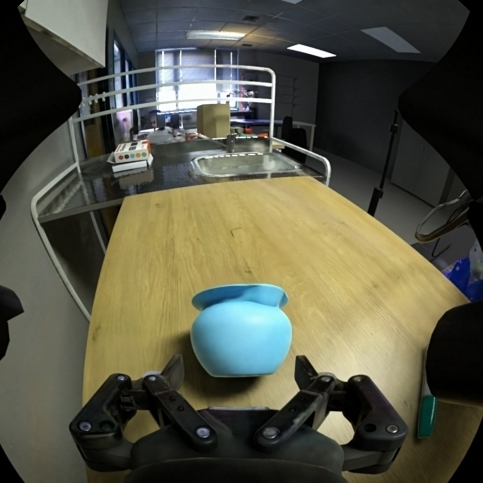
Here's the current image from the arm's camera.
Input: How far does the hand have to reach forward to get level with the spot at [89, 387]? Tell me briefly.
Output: Approximately 0.023 m.
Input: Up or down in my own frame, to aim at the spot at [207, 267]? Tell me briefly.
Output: In the picture, up.
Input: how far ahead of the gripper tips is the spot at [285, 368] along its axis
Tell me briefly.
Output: 0.064 m in the pointing direction.
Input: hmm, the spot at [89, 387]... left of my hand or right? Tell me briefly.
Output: Looks like left.
